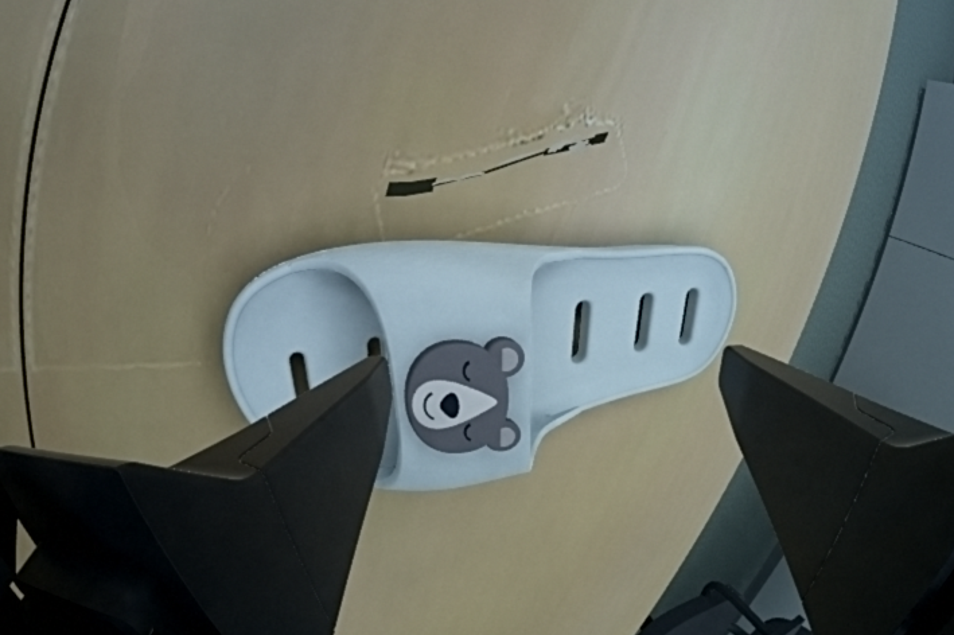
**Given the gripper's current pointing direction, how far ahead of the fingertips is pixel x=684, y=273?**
0.141 m

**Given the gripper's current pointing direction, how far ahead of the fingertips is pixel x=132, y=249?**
0.050 m

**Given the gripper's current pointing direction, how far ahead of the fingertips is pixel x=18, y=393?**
0.017 m

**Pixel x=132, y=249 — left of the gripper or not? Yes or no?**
yes

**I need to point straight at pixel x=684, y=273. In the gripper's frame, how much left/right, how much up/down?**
right by 0.076 m; down by 0.023 m

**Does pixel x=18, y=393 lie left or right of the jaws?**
left

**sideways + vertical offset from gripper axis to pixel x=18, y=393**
left by 0.210 m; down by 0.023 m

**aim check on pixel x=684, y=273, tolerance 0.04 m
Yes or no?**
no

